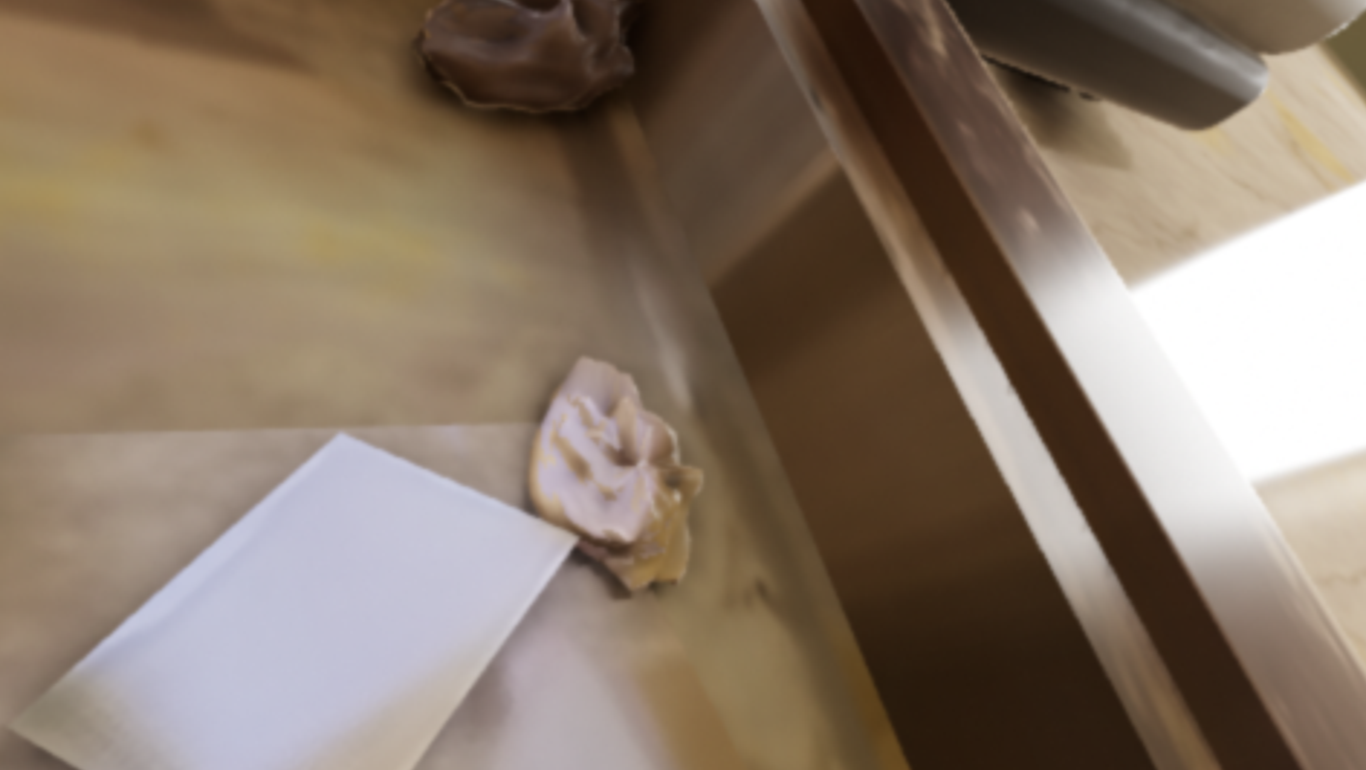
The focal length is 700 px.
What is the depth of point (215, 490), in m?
0.156
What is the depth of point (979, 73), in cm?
28.1
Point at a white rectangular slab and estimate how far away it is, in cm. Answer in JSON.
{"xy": [175, 719], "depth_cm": 11.9}
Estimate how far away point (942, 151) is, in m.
0.228
